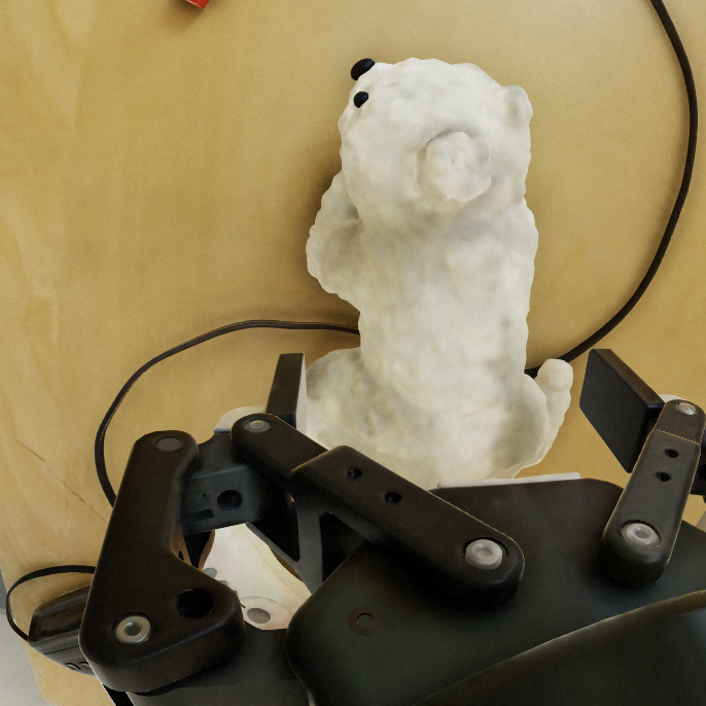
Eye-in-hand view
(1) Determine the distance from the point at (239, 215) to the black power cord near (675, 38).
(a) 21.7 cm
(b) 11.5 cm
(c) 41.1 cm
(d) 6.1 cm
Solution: a
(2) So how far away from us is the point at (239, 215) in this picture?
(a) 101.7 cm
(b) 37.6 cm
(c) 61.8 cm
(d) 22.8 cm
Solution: d
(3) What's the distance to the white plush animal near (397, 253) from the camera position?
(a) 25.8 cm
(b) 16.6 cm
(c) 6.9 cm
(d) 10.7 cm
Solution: b
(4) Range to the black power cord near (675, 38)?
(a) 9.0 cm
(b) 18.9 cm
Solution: b
